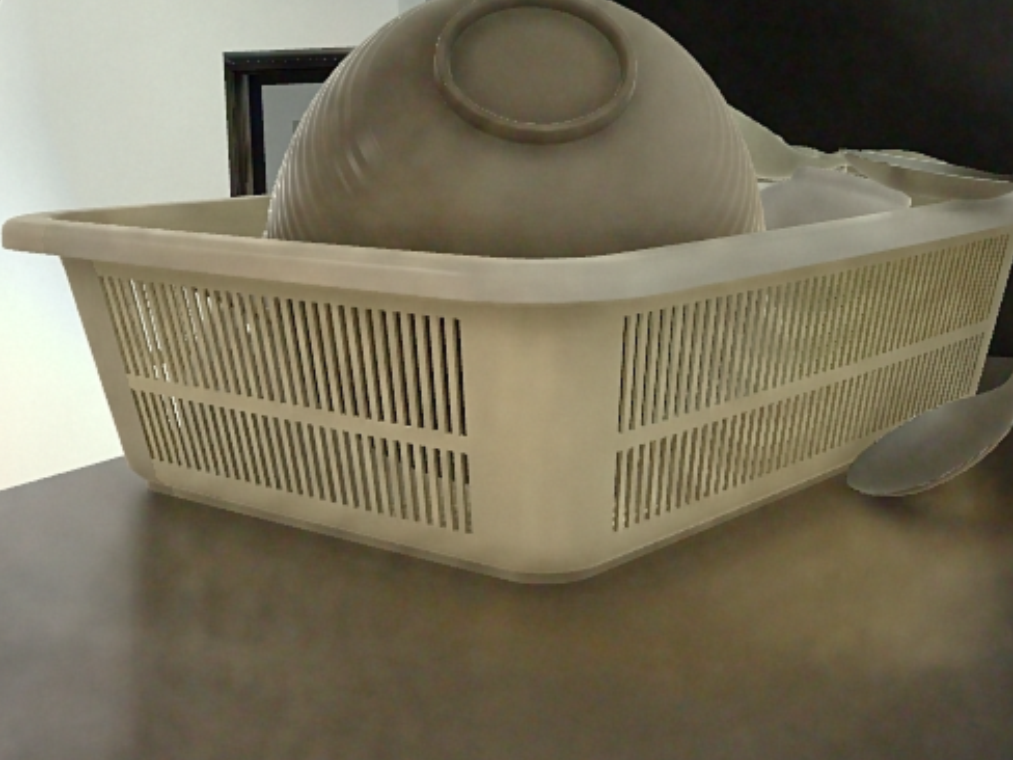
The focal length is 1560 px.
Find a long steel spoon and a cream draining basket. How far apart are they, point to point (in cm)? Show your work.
Long steel spoon: pixel (935, 432), depth ≈ 58.5 cm
Cream draining basket: pixel (522, 405), depth ≈ 44.2 cm
Offset across the image ≈ 15.9 cm
Depth offset = 58.5 − 44.2 = 14.3 cm
Distance = √(offset across the image² + depth offset²) = √(15.9² + 14.3²) = 21.4 cm
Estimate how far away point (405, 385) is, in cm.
47.7
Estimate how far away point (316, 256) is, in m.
0.451
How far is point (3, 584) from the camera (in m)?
0.479
